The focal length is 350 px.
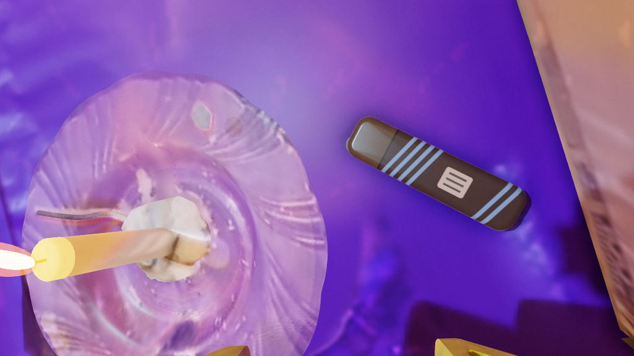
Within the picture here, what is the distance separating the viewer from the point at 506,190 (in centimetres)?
14.9

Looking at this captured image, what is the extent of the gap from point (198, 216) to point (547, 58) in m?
0.184

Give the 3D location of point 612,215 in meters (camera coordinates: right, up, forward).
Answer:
(0.109, -0.014, 0.129)

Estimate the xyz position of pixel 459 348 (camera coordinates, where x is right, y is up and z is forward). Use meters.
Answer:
(0.032, -0.038, 0.078)

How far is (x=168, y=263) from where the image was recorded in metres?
0.196

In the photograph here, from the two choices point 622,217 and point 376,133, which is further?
point 376,133

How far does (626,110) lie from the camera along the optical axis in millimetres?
104

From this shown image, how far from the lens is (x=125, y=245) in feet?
0.536

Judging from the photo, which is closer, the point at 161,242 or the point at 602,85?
the point at 602,85

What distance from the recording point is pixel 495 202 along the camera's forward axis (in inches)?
5.90

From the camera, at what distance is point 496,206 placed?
0.150 meters

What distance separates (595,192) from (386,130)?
0.086m

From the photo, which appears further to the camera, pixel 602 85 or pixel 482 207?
pixel 482 207

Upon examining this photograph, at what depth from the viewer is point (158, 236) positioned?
18.4 centimetres

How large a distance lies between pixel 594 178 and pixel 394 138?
7.8cm

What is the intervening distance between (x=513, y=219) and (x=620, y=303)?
5.2 centimetres

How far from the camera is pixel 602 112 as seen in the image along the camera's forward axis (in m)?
0.117
